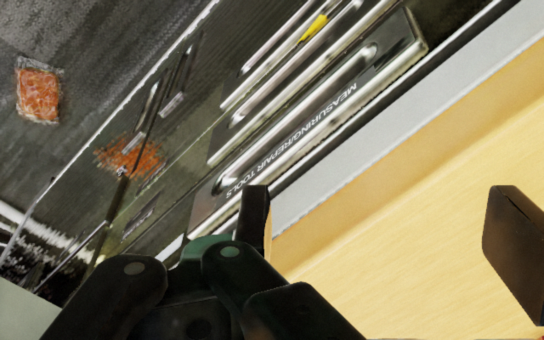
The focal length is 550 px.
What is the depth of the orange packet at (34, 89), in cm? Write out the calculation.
True size ≈ 10.5 cm
Edge pixels: (17, 88), (61, 91)
Apparent size = √((61 − 17)² + (91 − 88)²) = 44 px
Distance = focal length × true size / apparent size = 550 × 10.5 / 44 = 131.2 cm
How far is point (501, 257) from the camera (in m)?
0.15
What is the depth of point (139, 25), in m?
1.21
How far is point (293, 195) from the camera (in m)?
0.31
